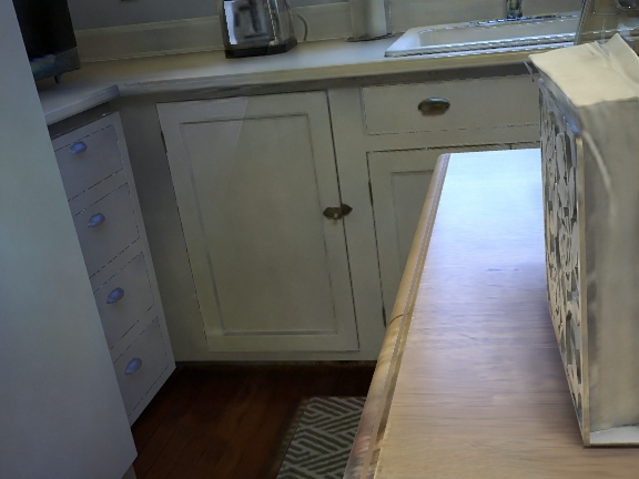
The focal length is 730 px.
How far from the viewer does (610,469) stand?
33.8 centimetres

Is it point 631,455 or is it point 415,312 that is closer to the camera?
point 631,455

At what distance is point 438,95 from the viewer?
174.5cm

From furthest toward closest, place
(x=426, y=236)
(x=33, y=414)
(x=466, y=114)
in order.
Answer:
1. (x=466, y=114)
2. (x=33, y=414)
3. (x=426, y=236)

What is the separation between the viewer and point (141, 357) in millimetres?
2041

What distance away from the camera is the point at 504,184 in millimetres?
760

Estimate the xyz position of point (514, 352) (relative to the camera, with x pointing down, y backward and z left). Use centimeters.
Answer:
(7.0, -44.8, -12.1)

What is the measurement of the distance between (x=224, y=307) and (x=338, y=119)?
0.667 metres

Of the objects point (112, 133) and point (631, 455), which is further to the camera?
point (112, 133)

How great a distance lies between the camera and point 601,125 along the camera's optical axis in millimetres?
307

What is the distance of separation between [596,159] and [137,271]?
1.830 meters

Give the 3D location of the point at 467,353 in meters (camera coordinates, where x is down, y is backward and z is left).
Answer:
(0.071, -0.454, -0.093)

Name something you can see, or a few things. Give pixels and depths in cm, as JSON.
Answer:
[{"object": "napkin holder", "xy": [553, 171], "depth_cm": 39.9}]

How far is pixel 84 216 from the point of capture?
1794mm

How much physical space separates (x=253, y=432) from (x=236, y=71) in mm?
942

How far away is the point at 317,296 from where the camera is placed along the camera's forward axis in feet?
6.708

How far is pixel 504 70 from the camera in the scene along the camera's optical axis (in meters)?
1.687

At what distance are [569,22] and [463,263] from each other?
5.465 feet
